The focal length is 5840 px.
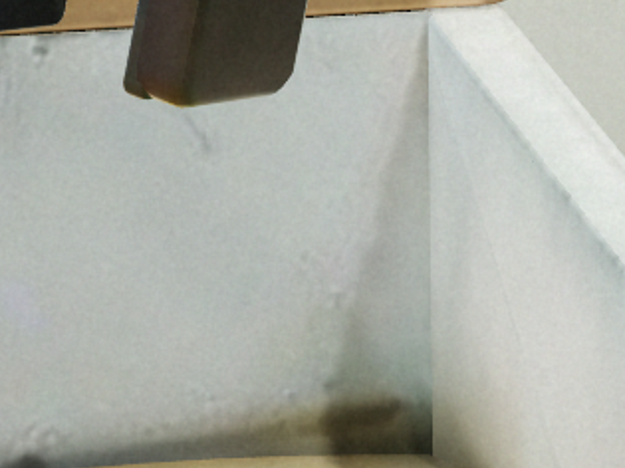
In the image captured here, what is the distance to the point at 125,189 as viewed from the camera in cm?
92.6

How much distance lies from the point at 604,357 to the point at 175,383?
0.451 feet

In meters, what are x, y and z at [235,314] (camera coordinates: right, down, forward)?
(-0.012, 0.013, 0.936)

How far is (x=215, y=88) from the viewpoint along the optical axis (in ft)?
1.841

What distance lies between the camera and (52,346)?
36.69 inches

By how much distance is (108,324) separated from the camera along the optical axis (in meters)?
0.932

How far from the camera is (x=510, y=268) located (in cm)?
87.6

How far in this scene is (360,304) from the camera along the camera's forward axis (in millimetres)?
939

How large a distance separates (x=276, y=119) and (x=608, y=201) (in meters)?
0.110

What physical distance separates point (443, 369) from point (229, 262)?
0.038 metres

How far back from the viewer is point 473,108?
896 mm

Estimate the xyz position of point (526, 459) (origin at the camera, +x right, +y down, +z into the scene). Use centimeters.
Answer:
(3.2, 3.4, 87.4)

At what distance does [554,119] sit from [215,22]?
1.033ft

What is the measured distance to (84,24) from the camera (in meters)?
0.919

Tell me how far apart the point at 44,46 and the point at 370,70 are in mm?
52

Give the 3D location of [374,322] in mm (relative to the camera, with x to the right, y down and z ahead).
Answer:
(10, 14, 941)

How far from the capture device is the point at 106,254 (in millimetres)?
929

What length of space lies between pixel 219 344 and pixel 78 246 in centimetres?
2.9
